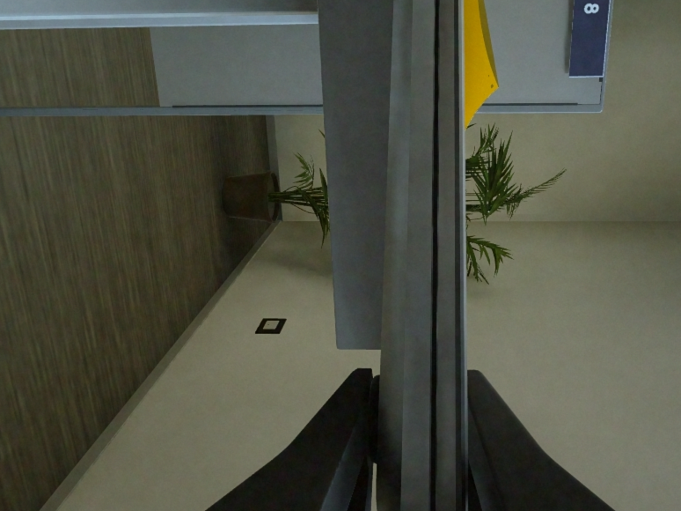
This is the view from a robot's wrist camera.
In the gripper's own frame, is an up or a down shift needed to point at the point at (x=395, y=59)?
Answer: In the end effector's frame, pointing straight at the point at (x=395, y=59) requires the gripper to move up.
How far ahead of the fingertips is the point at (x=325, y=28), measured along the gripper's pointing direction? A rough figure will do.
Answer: About 0.11 m along the axis.
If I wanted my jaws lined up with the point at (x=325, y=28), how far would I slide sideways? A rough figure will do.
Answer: Close to 0.03 m to the left.
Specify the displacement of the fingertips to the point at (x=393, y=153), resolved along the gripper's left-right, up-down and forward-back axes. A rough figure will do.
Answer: About 0.00 m to the left, 0.04 m up and 0.01 m forward.
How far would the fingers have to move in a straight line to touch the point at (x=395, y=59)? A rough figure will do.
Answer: The gap is 0.06 m.
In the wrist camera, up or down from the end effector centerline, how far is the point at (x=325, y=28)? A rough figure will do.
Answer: Go 0.04 m up.
